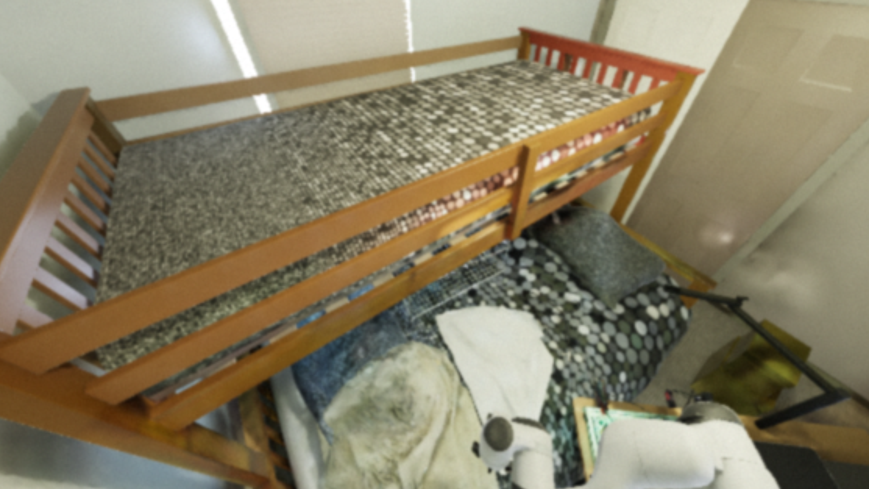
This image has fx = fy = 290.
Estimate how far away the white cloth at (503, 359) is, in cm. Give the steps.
Actual span ≈ 41.6 cm
Edge pixels: (463, 379), (542, 342)
Span in pixels = √((542 - 463)² + (379 - 342)²) = 87 px
Distance = focal length × actual span / span in pixels = 290 × 41.6 / 87 = 138.7 cm
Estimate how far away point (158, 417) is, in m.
0.60
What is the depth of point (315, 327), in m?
0.74
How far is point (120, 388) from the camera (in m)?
0.51
